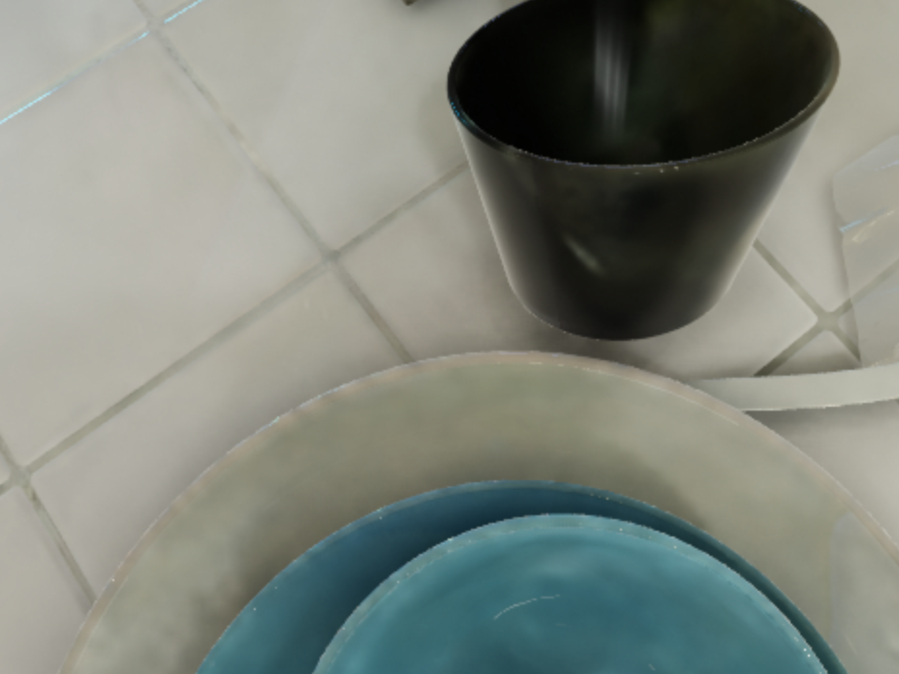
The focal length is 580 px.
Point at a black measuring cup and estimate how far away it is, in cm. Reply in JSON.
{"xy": [696, 111], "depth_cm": 16.3}
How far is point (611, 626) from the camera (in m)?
0.146
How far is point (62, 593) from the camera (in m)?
0.166
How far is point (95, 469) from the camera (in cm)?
17.4
